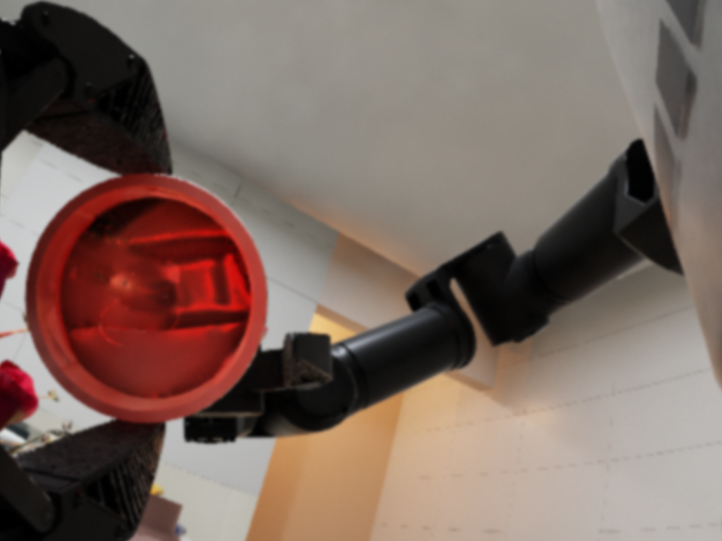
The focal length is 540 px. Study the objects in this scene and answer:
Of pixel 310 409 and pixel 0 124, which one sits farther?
pixel 310 409

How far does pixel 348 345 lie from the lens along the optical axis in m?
0.529

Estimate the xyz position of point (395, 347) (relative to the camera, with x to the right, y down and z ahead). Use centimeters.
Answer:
(3.5, 7.6, 53.6)

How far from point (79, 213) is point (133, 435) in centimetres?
7.5

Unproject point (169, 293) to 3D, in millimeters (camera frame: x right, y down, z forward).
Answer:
(-73, 9, 197)

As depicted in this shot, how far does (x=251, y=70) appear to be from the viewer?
1.993m

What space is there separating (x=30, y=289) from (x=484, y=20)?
172.7cm

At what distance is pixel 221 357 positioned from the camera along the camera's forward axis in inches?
7.55

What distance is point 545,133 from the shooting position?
193.3 cm

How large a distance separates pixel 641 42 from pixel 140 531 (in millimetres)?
361

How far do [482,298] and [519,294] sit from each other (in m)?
0.042

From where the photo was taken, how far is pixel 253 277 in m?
0.171

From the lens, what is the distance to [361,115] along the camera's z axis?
2.087m

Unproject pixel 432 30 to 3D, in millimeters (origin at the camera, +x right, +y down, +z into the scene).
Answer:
(243, -796, 1674)

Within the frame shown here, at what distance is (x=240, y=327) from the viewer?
0.648 ft

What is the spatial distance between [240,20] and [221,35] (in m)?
0.121

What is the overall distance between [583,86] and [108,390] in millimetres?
1885

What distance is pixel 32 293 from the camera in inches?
6.02

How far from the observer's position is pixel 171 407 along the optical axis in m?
0.163
